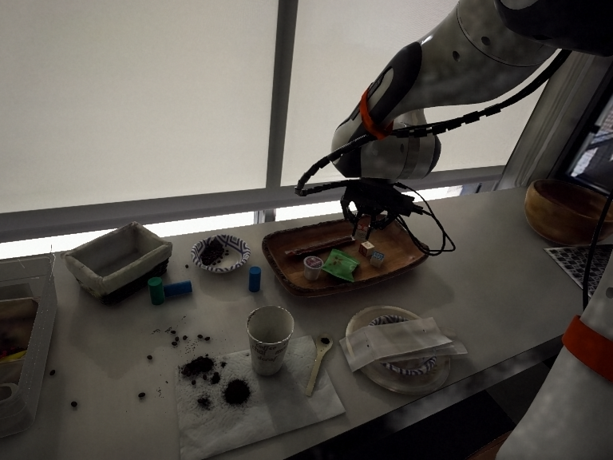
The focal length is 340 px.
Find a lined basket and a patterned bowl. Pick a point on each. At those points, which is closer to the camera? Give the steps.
Lined basket: at (95, 263), depth ≈ 80.2 cm
Patterned bowl: at (236, 255), depth ≈ 93.4 cm
Compare the depths: 80.2 < 93.4
Closer: lined basket
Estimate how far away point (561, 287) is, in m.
1.01
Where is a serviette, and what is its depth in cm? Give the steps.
Pixel: (285, 398)
Edges: (177, 416), (325, 368)
Size in pixels = √((325 − 177)² + (416 − 368)²) = 156 px
Real size ≈ 27.9 cm
Depth = focal length × real size / size in pixels = 340 × 27.9 / 156 = 60.8 cm
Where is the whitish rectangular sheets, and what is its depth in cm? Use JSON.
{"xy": [388, 336], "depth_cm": 72.1}
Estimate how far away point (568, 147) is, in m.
1.56
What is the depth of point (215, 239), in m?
0.94
